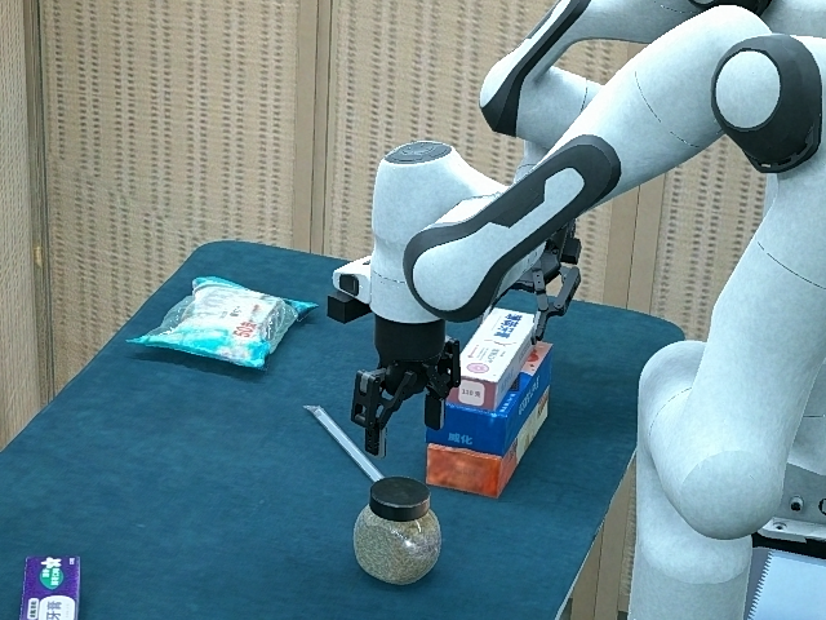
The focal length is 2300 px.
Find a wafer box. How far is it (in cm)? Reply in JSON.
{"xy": [493, 475], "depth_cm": 268.4}
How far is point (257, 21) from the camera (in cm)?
363.3
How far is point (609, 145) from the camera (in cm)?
214.2
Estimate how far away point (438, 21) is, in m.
3.515
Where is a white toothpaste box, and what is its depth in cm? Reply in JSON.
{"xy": [510, 337], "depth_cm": 275.5}
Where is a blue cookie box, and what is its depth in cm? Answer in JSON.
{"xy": [478, 425], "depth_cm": 267.2}
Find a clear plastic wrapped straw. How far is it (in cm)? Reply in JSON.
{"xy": [331, 426], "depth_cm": 280.4}
